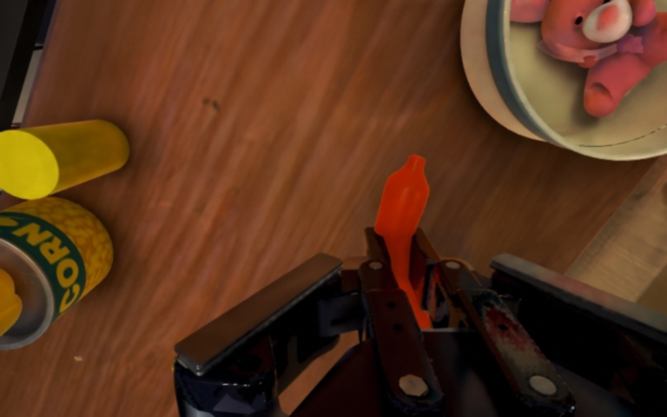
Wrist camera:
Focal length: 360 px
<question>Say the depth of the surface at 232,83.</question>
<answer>The surface at 232,83 is at a depth of 20.0 cm.</answer>
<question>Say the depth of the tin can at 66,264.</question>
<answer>The tin can at 66,264 is at a depth of 18.6 cm.</answer>
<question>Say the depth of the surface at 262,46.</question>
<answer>The surface at 262,46 is at a depth of 19.5 cm.</answer>
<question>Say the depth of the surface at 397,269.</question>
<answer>The surface at 397,269 is at a depth of 15.9 cm.</answer>
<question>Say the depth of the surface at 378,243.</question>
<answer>The surface at 378,243 is at a depth of 14.9 cm.</answer>
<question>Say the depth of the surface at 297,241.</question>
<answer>The surface at 297,241 is at a depth of 23.1 cm.</answer>
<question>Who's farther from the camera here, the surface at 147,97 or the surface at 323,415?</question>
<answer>Comparing the surface at 323,415 and the surface at 147,97, the more distant object is the surface at 147,97.</answer>
